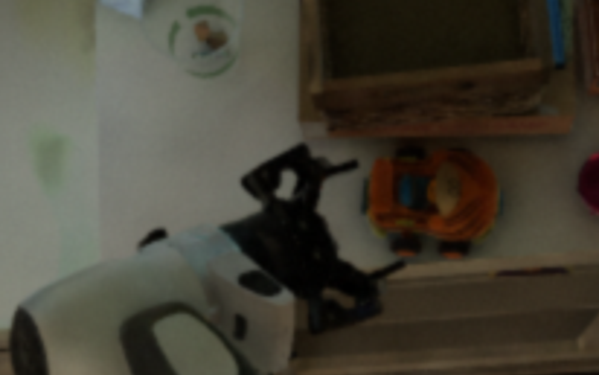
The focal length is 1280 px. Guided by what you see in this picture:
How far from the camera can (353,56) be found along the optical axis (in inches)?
45.71

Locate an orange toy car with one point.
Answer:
(437,196)

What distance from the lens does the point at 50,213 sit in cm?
144.3

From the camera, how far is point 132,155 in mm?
1229

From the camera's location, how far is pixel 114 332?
0.853m

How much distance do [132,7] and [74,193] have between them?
0.274 m

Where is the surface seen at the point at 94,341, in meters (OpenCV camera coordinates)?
(-0.136, 0.102, 0.845)

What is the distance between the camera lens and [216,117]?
1.230 metres

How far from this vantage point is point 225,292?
0.913 metres

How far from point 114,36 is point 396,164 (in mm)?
315

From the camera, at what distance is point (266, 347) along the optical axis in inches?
35.91

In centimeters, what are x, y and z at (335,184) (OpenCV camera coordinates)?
(3.4, -0.2, 120.3)

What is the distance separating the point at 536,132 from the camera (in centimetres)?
118.9
